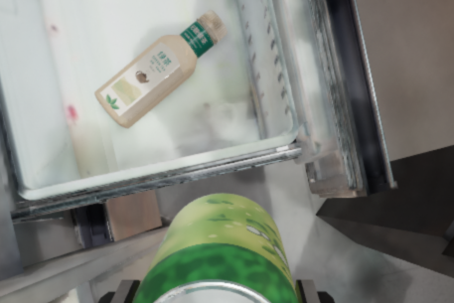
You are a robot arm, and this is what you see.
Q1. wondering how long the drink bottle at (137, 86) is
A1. approx. 17.9 centimetres

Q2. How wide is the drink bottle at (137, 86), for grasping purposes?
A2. approx. 6.4 centimetres

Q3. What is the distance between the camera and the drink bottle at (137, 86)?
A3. approx. 61.6 centimetres

